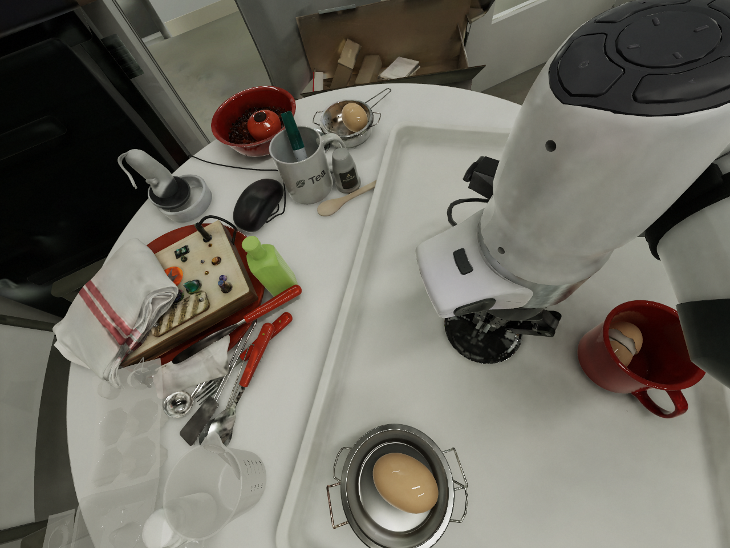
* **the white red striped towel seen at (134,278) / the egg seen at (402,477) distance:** 0.409 metres
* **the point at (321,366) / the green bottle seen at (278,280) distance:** 0.134 metres
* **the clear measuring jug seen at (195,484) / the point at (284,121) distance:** 0.490 metres
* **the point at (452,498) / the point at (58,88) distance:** 0.940 metres
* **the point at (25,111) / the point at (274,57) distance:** 0.530 metres
